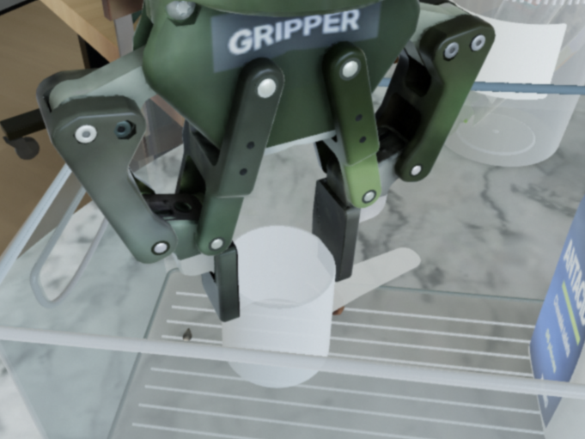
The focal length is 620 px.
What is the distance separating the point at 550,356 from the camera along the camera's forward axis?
271 millimetres

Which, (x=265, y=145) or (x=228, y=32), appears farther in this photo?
(x=265, y=145)

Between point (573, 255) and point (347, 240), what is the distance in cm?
8.7

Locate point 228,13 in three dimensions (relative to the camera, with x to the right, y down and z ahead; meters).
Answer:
(-0.016, -0.051, 0.152)

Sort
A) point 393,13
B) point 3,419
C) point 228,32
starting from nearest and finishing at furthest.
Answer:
1. point 228,32
2. point 393,13
3. point 3,419

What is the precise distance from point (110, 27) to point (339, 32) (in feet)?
1.861

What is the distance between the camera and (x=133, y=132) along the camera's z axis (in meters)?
0.159

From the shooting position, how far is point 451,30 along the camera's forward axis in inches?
7.45

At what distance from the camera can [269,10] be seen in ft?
0.436

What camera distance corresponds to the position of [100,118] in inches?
5.96

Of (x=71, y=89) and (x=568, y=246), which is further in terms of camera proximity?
(x=568, y=246)

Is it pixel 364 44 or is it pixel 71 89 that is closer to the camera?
pixel 71 89

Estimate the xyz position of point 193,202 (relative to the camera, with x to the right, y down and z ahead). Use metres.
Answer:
(-0.032, -0.006, 0.203)

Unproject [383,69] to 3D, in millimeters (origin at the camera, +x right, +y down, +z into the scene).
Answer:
(27, -45, 187)

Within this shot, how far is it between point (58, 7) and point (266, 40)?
27.05 inches

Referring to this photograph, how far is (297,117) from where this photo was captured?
18.3cm

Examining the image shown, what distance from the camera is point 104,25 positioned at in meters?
0.674

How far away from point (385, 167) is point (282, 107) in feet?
0.184

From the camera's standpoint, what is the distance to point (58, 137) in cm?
15.0

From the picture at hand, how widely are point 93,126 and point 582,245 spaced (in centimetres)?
17.8

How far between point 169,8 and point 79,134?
3.8 cm

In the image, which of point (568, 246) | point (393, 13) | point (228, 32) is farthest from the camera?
point (568, 246)

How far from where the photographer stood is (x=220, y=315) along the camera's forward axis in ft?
0.746
